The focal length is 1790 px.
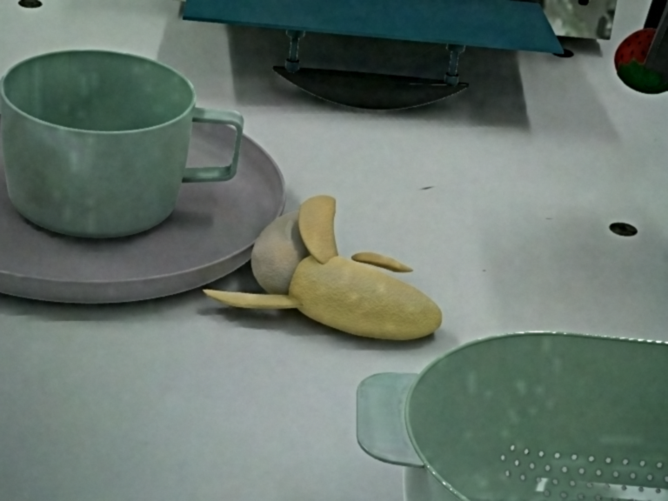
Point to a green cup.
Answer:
(82,107)

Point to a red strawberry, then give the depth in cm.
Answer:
(632, 70), 118.3 cm

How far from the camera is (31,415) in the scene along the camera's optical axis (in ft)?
3.207

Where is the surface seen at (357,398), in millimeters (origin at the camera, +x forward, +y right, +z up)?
(852, 11, -71)

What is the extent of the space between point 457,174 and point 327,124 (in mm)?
113

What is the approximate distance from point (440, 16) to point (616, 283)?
317 millimetres

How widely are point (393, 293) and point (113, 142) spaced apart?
0.196m

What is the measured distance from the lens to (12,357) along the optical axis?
40.34 inches

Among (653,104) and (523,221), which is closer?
(523,221)

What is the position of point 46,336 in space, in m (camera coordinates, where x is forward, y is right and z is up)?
(1.047, -0.168, -0.050)

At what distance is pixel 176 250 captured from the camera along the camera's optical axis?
1.141 metres

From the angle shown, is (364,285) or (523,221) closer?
(364,285)

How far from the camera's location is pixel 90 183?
1.110m

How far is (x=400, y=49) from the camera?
4.833ft

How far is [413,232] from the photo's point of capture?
120.3 cm

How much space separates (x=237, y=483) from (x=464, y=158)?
0.436 m

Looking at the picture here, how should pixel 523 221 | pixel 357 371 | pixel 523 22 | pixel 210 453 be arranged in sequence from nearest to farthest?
pixel 210 453
pixel 357 371
pixel 523 221
pixel 523 22

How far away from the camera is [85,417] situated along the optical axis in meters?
0.981

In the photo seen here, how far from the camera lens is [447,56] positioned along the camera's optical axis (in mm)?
1469
